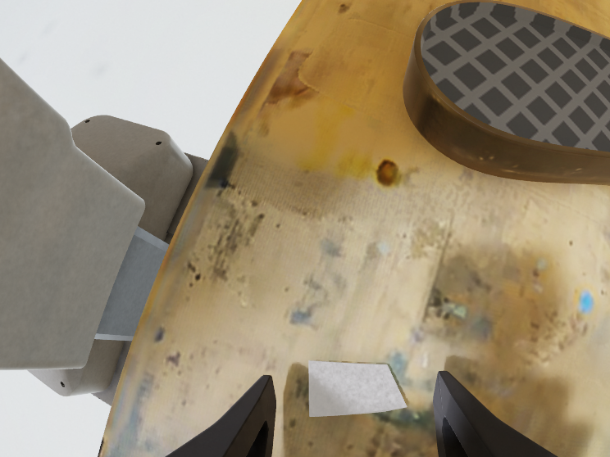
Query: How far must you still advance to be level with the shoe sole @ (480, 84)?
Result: I'd say 6.2cm.
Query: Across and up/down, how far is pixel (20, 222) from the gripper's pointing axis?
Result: The gripper should go 20.0cm left and 2.6cm up.
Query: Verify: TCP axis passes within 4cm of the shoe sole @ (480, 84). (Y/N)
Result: N
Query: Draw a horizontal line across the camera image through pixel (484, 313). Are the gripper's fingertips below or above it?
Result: The gripper's fingertips appear below pixel (484, 313) in the camera image.
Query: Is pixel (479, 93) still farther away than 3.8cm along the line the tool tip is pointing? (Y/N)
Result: Y
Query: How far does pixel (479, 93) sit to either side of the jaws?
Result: 4.8cm right or so.
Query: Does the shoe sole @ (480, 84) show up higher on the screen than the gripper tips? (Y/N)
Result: Y.
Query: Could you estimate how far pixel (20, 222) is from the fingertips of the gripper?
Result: I'd put it at 21.6cm.
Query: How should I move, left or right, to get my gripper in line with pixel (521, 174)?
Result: For pixel (521, 174), it's right.
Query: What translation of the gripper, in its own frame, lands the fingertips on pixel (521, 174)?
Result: Go 6.8cm right, 5.4cm up and 5.9cm forward.
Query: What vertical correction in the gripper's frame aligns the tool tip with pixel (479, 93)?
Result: You'd move 8.6cm up.
